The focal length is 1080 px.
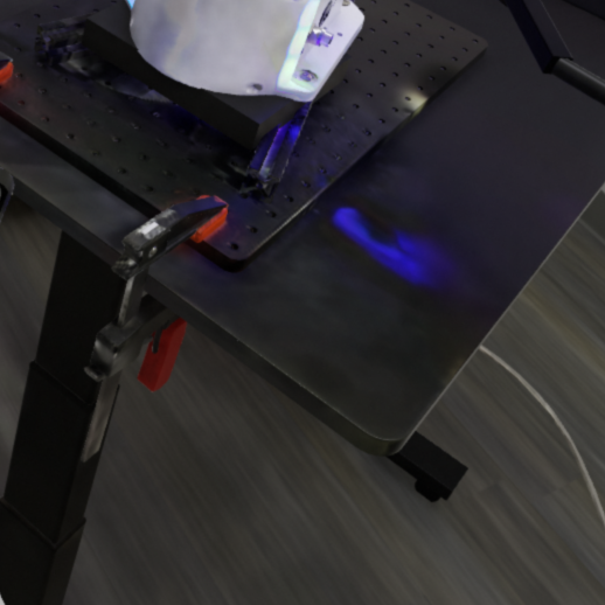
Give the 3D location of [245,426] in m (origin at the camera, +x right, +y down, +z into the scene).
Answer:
(-0.105, 0.216, 1.986)

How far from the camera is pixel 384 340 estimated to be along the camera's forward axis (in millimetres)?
757

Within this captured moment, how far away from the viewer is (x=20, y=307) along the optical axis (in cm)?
200.5

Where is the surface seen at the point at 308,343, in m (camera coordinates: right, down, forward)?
(0.003, 0.026, 0.733)

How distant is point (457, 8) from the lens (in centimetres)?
113.0

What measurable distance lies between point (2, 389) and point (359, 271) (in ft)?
4.019

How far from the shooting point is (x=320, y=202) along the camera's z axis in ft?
2.756

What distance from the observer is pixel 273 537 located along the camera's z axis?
1855mm

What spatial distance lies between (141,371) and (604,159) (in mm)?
452

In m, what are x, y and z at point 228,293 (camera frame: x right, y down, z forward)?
(-0.051, -0.006, 0.743)

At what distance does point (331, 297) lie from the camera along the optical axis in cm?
77.1

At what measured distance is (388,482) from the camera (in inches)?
78.87

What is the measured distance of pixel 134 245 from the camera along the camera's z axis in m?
0.684

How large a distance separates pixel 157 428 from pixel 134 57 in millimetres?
1184

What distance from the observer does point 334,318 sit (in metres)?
0.757
